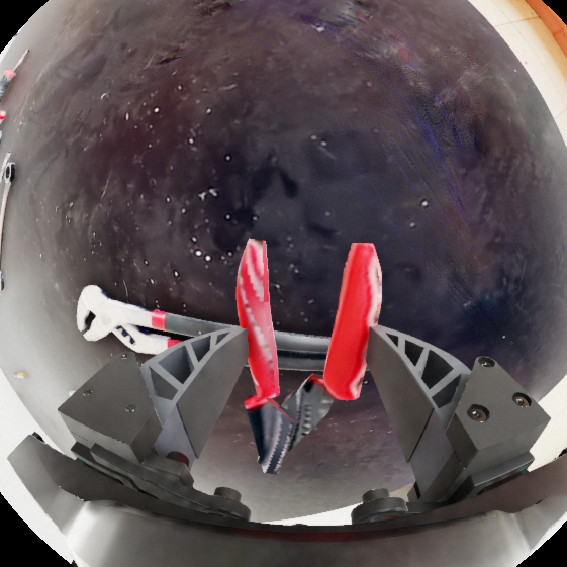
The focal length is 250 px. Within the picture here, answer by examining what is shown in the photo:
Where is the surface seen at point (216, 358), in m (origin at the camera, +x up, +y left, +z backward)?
(-0.026, 0.024, -0.085)

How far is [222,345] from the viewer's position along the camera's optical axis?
3.57 inches

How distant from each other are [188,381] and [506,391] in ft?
0.29

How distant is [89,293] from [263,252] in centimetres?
16.4

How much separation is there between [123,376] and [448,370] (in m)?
0.10

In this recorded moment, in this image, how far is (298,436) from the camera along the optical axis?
0.12 metres

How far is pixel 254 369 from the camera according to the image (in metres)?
0.12

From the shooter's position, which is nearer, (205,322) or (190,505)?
(190,505)

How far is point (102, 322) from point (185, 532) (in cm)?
21.2

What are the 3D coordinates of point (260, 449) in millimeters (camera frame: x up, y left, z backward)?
(-94, 14, -123)

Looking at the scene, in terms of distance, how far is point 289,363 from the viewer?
6.03 inches

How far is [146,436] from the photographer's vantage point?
4.2cm

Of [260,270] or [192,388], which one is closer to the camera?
[192,388]

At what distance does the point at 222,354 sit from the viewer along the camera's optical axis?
9.0cm

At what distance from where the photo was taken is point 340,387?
0.11m

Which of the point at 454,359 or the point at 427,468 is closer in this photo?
the point at 427,468

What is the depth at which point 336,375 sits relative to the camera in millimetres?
114
